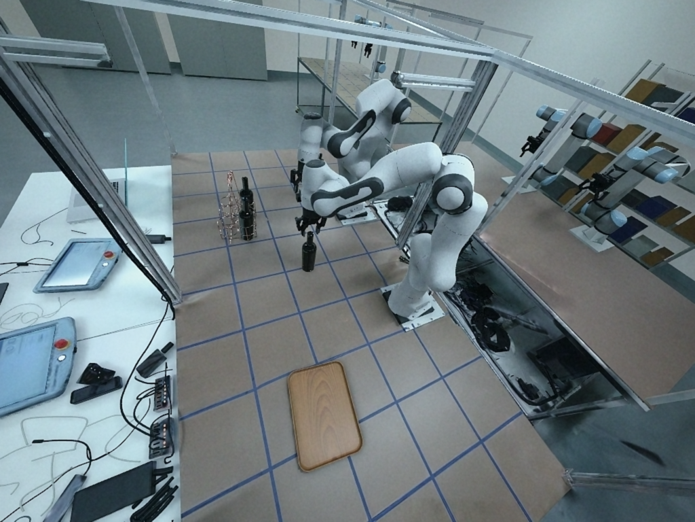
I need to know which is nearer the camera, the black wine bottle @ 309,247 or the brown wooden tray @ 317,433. In the depth comparison of the black wine bottle @ 309,247 and the brown wooden tray @ 317,433, the closer one is the brown wooden tray.
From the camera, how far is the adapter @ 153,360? The z-distance from the camera to the adapter @ 153,360 is 924 mm.
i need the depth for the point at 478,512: The distance between the lens and the point at 478,512 is 769 mm.
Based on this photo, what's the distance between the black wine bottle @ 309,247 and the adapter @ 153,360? The actual distance between the black wine bottle @ 309,247 and the adapter @ 153,360 is close to 748 mm.
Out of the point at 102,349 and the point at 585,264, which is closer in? Out of the point at 102,349 and the point at 585,264, closest to the camera is the point at 102,349.
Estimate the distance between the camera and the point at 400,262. The point at 400,262 sits 1406 mm from the camera.
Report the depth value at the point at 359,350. The estimated depth of the point at 359,350 from the camera is 1036 mm.
